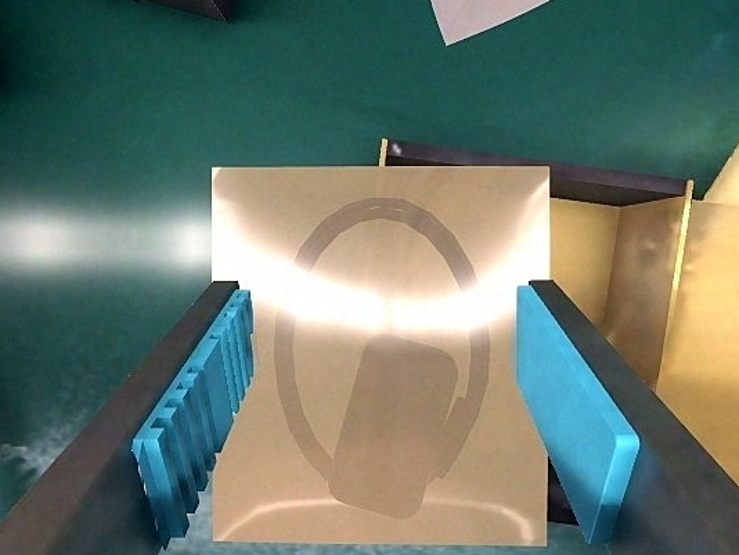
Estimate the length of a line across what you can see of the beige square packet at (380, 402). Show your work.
Actual size ≈ 9.0 cm
Edge pixels: (380, 166), (380, 543)
Apparent size = 543 - 166 = 377 px
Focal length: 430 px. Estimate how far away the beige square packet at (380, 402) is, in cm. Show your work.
Distance = focal length × actual size / apparent size = 430 × 9.0 / 377 = 10.3 cm
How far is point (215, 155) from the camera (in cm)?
15.7
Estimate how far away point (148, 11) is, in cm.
15.6
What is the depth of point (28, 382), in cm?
15.9
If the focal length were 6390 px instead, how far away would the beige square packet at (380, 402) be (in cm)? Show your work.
Distance = focal length × actual size / apparent size = 6390 × 9.0 / 377 = 152.5 cm
